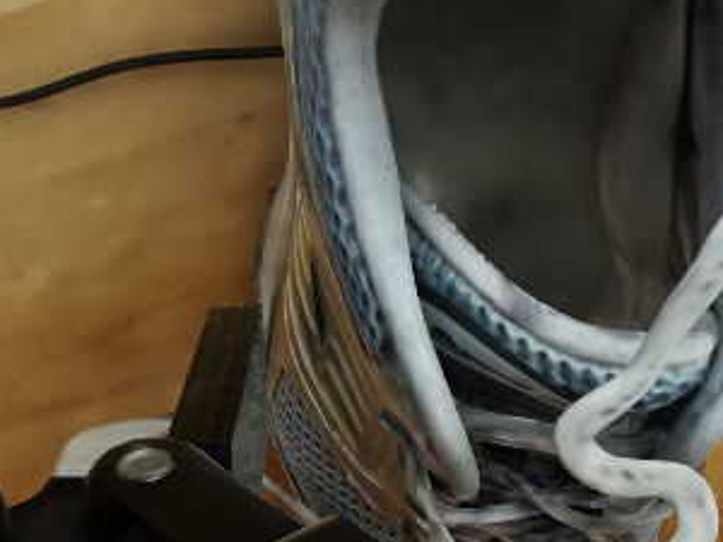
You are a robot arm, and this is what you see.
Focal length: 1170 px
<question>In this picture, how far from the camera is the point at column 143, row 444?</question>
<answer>115 millimetres</answer>
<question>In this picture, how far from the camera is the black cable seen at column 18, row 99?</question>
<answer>265 millimetres</answer>
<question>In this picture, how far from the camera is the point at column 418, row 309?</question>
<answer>176 millimetres</answer>
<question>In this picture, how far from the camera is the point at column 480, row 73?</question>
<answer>233 millimetres</answer>
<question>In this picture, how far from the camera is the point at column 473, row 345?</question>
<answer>177 millimetres</answer>
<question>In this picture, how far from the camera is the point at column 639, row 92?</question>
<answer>226 millimetres</answer>
